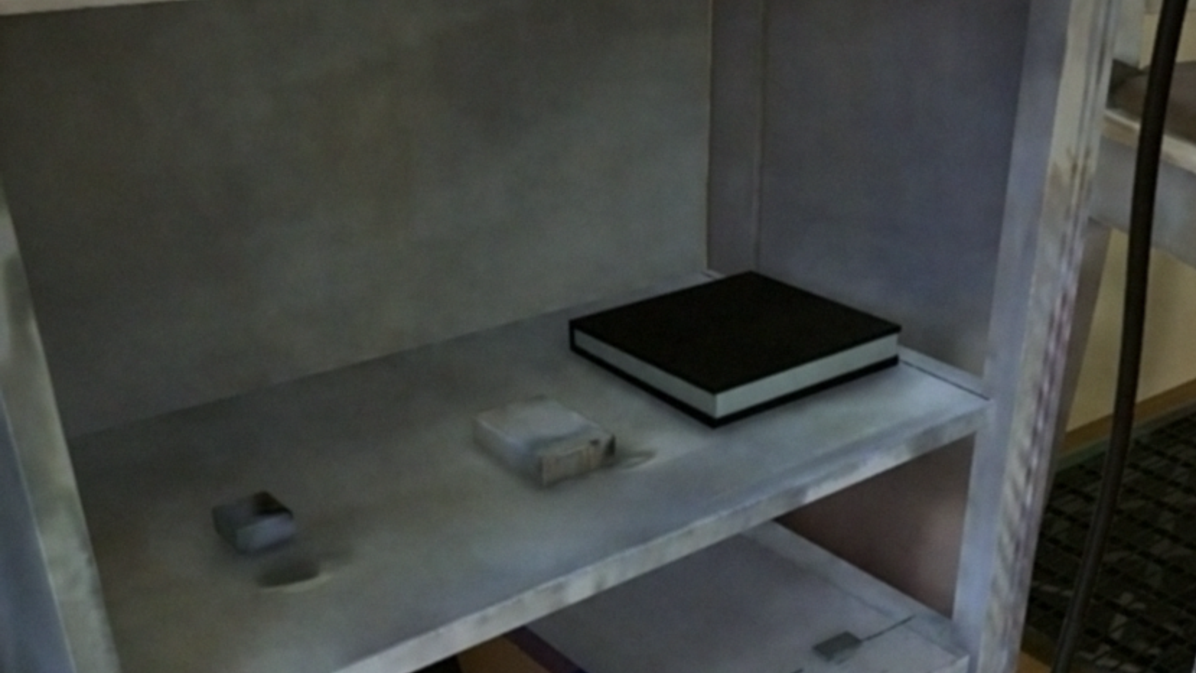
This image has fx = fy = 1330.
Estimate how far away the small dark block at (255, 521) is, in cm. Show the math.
Real size ≈ 3.7 cm
Opposite edges: (218, 534), (289, 510)
Apparent size = sqrt((289 - 218)^2 + (534 - 510)^2) = 75 px
Depth = focal length * real size / apparent size = 1330 * 3.7 / 75 = 65.6 cm
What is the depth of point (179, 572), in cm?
63.0
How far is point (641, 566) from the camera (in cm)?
66.9
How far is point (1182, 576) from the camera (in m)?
1.29
